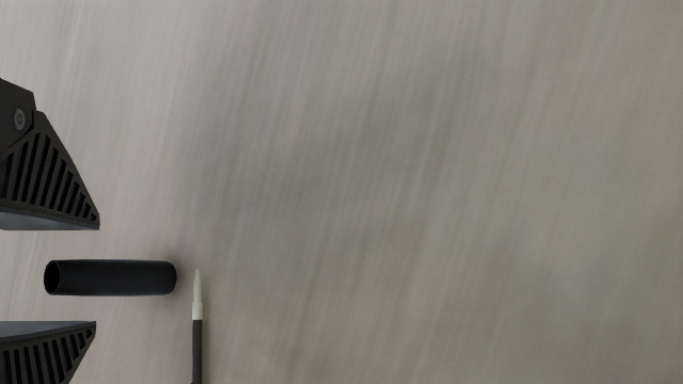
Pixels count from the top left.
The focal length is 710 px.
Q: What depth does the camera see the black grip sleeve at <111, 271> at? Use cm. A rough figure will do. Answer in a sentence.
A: Relative to the camera, the black grip sleeve at <111, 271> sits at a depth of 20 centimetres.
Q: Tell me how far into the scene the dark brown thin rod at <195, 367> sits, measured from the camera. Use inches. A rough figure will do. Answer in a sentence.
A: The dark brown thin rod at <195, 367> appears at a camera distance of 8 inches.
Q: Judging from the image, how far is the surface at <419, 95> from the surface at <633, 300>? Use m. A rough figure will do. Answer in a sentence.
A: The straight-line distance between the surface at <419, 95> and the surface at <633, 300> is 0.07 metres.
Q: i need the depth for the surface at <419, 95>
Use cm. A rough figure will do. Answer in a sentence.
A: Looking through the camera, the surface at <419, 95> is about 17 centimetres away.
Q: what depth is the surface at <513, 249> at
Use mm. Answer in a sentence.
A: The range from the camera to the surface at <513, 249> is 149 millimetres.
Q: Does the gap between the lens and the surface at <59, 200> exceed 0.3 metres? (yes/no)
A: no
